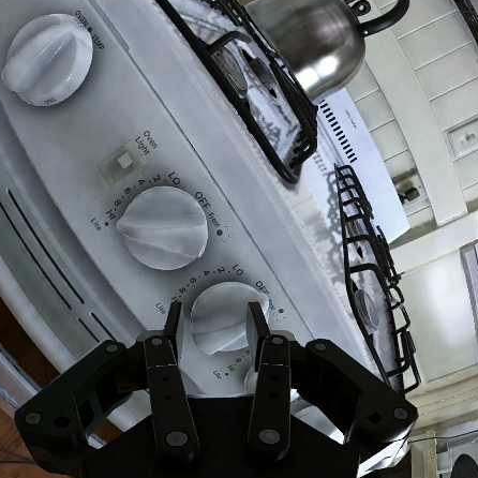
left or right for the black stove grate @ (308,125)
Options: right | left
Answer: right
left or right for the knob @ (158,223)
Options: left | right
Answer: left
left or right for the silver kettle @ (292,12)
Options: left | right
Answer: right
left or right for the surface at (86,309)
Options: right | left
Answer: left
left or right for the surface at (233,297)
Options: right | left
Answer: right
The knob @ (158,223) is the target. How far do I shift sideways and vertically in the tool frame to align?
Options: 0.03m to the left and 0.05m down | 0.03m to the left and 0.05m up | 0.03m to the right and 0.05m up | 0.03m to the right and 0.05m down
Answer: 0.03m to the left and 0.05m up
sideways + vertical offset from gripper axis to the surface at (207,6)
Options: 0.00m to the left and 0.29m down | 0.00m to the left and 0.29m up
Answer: 0.00m to the left and 0.29m up
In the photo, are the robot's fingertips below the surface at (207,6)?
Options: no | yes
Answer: yes
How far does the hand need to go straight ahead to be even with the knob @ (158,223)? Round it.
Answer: 0.01m
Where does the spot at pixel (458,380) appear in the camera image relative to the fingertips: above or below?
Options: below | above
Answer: below
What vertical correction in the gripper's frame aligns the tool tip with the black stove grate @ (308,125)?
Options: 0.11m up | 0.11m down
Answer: 0.11m up
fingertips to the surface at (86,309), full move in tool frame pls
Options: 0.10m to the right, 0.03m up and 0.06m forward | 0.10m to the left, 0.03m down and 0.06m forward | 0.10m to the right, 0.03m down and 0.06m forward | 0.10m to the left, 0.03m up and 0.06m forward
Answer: 0.10m to the left, 0.03m down and 0.06m forward
